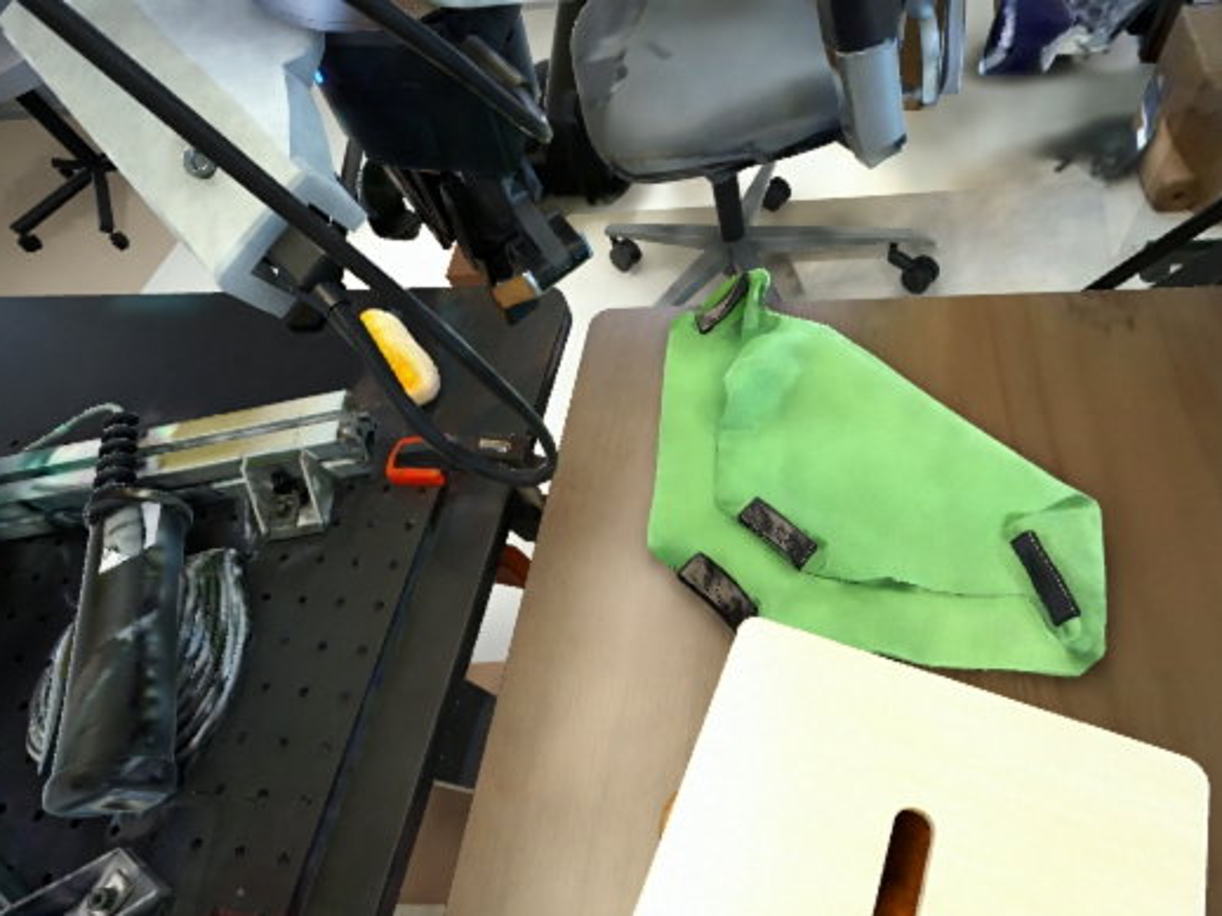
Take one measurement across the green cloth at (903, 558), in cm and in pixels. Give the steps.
True size ≈ 28.2 cm
Edges: (664, 391), (1071, 675)
Size in the image = √((1071 - 664)² + (675 - 391)²) = 496 px
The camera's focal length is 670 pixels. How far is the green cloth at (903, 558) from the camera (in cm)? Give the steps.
Depth = focal length × true size / size in the image = 670 × 28.2 / 496 = 38.1 cm
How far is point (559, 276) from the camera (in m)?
0.27
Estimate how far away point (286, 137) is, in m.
0.16
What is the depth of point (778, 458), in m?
0.41
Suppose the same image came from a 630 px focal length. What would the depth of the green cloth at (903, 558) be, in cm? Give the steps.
Depth = focal length × true size / size in the image = 630 × 28.2 / 496 = 35.8 cm
